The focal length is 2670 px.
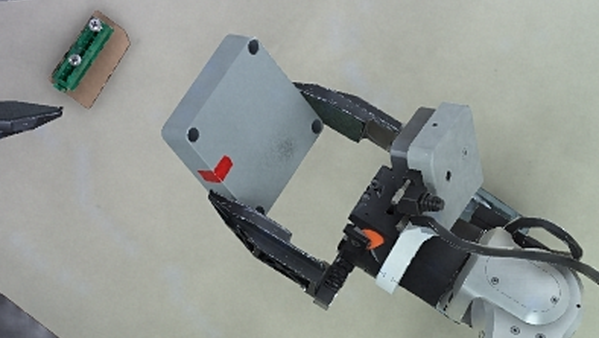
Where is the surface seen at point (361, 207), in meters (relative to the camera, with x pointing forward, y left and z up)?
(1.451, -0.033, -0.021)

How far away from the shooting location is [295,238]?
5.388ft

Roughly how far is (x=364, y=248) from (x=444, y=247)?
1.74 inches

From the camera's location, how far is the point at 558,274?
1.454m

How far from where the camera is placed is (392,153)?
4.639ft

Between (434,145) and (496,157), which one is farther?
(496,157)

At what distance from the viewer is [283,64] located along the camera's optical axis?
1.647 metres

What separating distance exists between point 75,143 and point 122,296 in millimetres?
99

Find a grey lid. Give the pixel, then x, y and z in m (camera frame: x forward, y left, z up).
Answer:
[254, 107], at (1.472, 0.025, 0.034)

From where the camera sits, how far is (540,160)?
5.344 feet

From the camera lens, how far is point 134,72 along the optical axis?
1.657m

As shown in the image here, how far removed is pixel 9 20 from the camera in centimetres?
166.6

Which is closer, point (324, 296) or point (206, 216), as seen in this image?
point (324, 296)

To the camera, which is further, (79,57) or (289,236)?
(79,57)

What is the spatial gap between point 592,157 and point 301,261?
0.249 meters

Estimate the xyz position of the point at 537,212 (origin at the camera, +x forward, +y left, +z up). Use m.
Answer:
(1.628, -0.145, -0.026)

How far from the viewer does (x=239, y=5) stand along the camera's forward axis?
165.2cm

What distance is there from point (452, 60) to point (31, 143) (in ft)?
0.875
